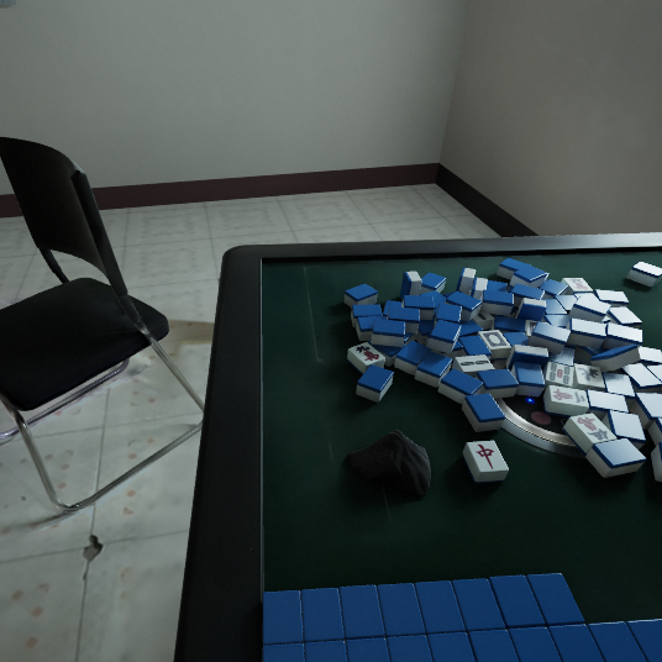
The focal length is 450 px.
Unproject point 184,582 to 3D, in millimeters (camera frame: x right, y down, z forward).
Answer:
(-140, 240, 373)

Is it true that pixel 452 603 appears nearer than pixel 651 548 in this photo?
Yes

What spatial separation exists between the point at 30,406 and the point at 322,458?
2.984 ft

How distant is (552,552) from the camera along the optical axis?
0.43 m

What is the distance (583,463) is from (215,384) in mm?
468

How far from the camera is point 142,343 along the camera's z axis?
1.28 metres

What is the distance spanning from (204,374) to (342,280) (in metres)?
1.14

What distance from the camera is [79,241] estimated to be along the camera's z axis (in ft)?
4.28

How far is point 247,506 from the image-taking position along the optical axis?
1.443 ft

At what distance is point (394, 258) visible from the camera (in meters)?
0.95

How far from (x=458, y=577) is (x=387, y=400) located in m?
0.25

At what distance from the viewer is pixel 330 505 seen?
459 mm

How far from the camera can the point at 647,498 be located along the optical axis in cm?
49.1

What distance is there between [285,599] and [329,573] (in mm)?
58

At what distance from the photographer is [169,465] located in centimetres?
142.8

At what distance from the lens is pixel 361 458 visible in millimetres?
503

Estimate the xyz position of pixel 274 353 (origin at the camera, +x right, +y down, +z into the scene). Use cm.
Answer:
(-8.8, 4.9, 68.3)

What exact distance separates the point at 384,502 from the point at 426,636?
15.2cm

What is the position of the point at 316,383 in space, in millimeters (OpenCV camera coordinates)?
(-24, 86, 630)
